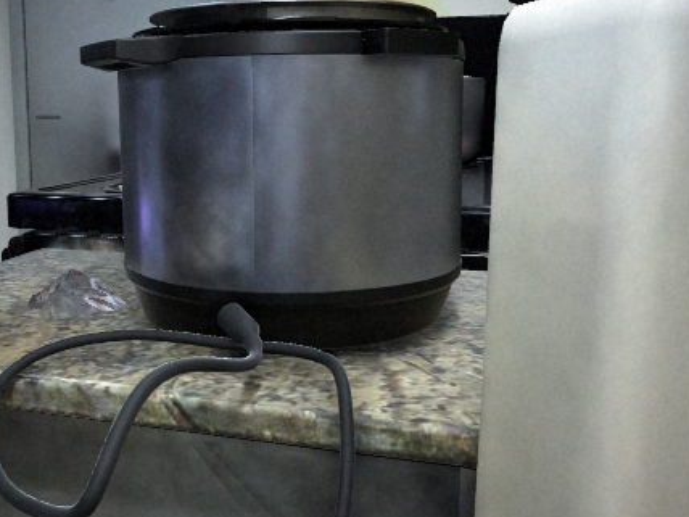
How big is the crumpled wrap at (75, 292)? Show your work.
Actual size ≈ 6.2 cm
Edge pixels: (29, 300), (109, 287)
Size in pixels = sqrt((109 - 29)^2 + (300 - 287)^2) = 81 px
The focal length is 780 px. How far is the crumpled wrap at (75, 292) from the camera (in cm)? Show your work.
Depth = focal length * actual size / size in pixels = 780 * 6.2 / 81 = 59.7 cm
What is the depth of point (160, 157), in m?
0.468
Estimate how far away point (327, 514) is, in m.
0.393
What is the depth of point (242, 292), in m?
0.449
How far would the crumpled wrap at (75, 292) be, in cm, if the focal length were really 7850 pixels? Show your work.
Depth = focal length * actual size / size in pixels = 7850 * 6.2 / 81 = 600.9 cm
